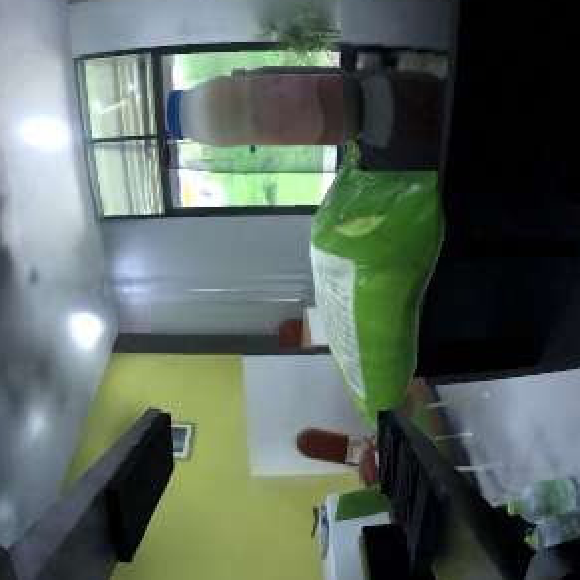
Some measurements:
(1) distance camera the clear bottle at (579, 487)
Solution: 51.9 inches
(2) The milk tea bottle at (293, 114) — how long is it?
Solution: 6.0 inches
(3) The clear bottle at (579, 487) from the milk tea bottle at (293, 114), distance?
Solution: 70.8 inches
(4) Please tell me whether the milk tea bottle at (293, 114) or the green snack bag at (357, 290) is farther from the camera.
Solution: the milk tea bottle
